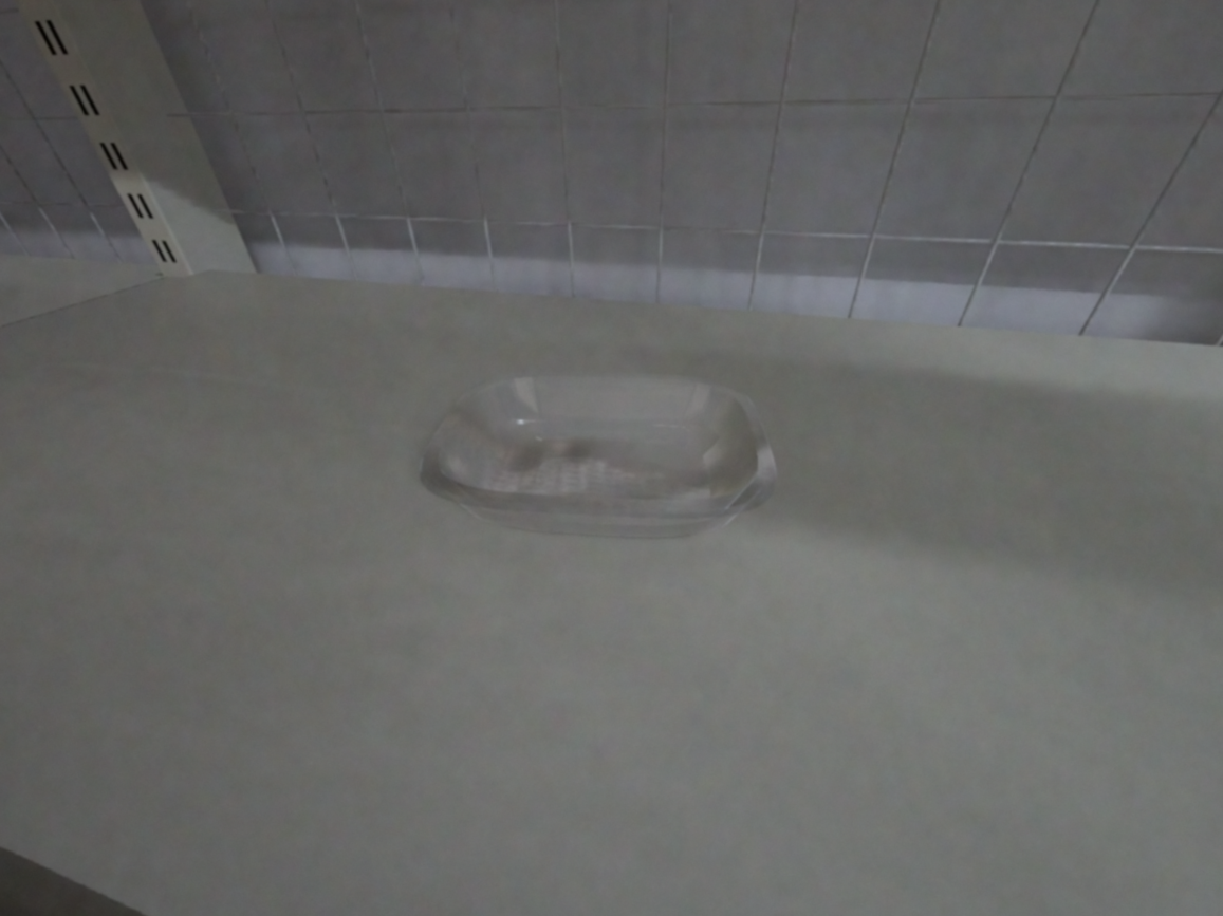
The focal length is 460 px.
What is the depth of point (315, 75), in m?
0.335
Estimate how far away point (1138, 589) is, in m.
0.121
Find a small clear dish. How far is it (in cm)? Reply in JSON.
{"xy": [705, 466], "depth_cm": 15.9}
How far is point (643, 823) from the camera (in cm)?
8.3
